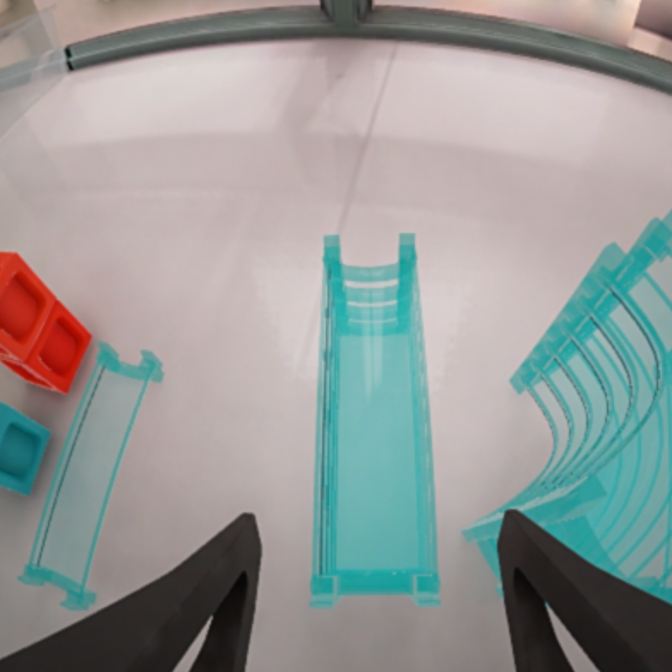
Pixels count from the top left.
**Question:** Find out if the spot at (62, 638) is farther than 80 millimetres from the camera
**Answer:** nope

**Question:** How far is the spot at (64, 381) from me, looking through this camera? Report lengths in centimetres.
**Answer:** 23.9

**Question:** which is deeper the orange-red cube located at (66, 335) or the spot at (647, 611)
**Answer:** orange-red cube located at (66, 335)

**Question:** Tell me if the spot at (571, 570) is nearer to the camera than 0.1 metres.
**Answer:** yep

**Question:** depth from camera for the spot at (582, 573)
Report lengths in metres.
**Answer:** 0.061

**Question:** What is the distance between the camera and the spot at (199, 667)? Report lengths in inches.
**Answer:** 3.0

